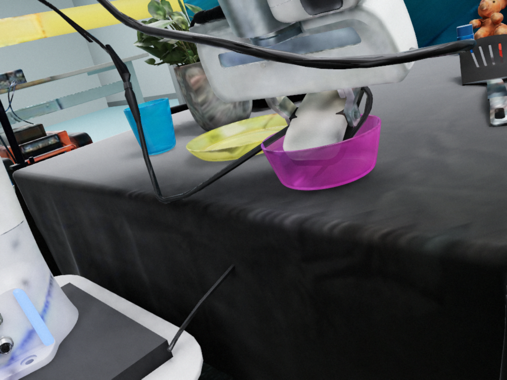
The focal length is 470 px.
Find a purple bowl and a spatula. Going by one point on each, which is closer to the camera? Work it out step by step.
Purple bowl: pixel (331, 174), depth ≈ 41.5 cm
Spatula: pixel (493, 77), depth ≈ 68.6 cm
Depths: 41.5 < 68.6
Closer: purple bowl
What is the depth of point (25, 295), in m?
0.496
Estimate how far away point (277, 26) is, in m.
0.358
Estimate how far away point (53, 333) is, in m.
0.521
